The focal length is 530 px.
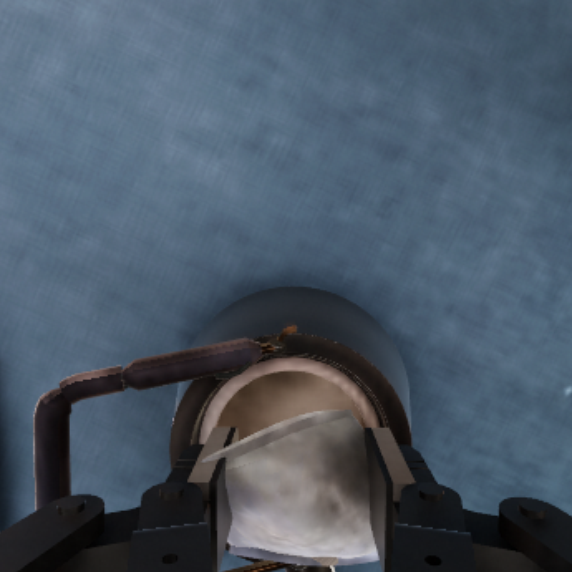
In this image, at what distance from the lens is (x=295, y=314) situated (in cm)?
18.6

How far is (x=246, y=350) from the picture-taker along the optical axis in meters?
0.162

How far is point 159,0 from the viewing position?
0.695ft

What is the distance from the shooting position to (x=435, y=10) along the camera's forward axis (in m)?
0.209

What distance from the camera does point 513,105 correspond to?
211 millimetres

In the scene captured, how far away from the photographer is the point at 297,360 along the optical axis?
0.174 meters

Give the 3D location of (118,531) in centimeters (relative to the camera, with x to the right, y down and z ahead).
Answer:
(-3.3, 4.8, 10.5)

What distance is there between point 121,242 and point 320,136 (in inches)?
3.71

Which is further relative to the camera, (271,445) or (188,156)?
(188,156)

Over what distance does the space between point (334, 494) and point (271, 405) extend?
8.8 cm

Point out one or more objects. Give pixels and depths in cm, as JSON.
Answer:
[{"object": "tea bag", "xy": [322, 496], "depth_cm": 13.4}]

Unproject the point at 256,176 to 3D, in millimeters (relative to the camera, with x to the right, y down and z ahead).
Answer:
(-12, -46, 218)

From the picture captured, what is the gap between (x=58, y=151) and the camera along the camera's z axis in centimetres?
21.9

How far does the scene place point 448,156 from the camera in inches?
8.44

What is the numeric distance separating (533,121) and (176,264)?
0.521ft

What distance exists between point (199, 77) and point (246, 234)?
0.067 metres

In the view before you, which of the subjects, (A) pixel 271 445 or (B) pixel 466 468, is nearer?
(A) pixel 271 445
